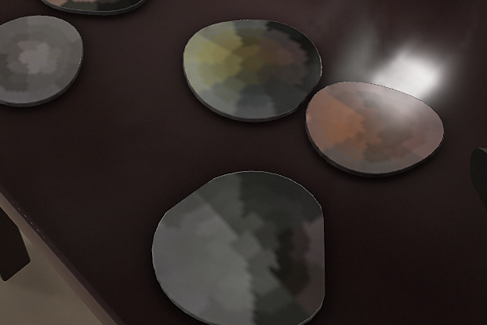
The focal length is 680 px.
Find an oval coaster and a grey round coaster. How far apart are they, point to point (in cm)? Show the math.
Oval coaster: pixel (404, 133), depth: about 34.4 cm
Grey round coaster: pixel (210, 245), depth: about 30.3 cm
Gap across the image: about 11.0 cm
Depth gap = 34.4 - 30.3 = 4.1 cm
Total distance = sqrt(gap across the image^2 + depth gap^2) = sqrt(11.0^2 + 4.1^2) = 11.7 cm
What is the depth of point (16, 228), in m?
0.943
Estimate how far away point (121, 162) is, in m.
0.335
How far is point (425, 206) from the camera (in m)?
0.322
